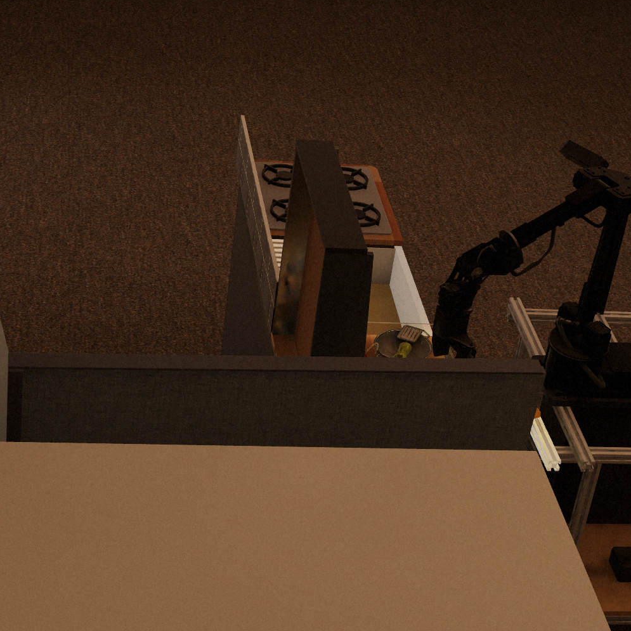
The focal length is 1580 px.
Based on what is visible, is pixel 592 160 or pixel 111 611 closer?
pixel 111 611

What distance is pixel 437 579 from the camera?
72.88 inches

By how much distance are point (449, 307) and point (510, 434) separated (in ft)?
0.692

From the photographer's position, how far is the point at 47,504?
188.1 centimetres

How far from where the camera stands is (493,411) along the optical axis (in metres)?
2.233

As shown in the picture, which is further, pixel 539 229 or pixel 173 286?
pixel 173 286

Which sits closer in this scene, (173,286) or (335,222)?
(335,222)

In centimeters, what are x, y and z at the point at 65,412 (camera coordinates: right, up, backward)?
(-33.7, -13.0, -211.7)

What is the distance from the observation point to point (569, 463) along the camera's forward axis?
9.242 ft

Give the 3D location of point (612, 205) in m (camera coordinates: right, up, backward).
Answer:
(0.446, 0.166, -2.369)

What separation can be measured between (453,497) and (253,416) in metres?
0.330

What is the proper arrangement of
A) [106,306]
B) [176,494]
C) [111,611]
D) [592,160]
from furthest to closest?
[106,306], [592,160], [176,494], [111,611]

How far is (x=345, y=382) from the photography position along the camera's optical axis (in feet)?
7.087

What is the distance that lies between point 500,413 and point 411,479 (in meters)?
0.275

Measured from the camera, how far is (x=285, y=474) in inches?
78.20

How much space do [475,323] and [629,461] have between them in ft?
4.237

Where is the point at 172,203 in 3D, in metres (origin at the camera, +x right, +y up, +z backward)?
(-0.374, 0.293, -4.130)

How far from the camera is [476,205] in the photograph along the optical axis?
4335mm

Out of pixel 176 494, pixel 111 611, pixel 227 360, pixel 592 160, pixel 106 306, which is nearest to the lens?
pixel 111 611

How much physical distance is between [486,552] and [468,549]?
2.2cm

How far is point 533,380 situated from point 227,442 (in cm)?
43.7

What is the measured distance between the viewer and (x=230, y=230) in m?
4.045

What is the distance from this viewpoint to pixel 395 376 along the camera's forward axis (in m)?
2.167
